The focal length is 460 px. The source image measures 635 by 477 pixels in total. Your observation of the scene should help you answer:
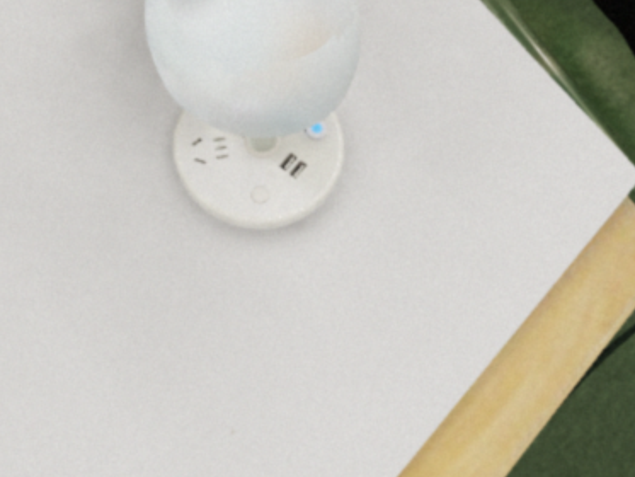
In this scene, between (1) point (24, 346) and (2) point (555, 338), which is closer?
(1) point (24, 346)

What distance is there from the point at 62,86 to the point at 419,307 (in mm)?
300

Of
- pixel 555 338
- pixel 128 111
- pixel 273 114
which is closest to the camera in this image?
pixel 273 114

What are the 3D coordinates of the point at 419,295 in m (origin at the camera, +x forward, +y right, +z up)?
(0.345, 0.079, -0.042)

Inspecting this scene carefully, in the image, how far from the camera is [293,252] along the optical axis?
0.339 meters

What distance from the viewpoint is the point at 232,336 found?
0.326m

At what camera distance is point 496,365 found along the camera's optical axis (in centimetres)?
36.3

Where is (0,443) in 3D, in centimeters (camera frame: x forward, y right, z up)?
(30.3, -17.4, -11.2)

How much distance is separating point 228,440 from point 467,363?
6.71 inches

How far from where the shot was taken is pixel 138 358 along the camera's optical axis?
1.041ft

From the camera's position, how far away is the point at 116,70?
34.4 centimetres

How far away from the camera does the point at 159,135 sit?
1.117ft

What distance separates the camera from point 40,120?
0.332 metres

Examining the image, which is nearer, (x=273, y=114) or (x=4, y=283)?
(x=273, y=114)

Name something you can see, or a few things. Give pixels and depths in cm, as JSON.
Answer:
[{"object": "white desk lamp", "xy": [239, 41], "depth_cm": 16.1}]

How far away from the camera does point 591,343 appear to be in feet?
1.231

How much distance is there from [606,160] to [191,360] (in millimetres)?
383

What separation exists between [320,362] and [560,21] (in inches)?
48.99
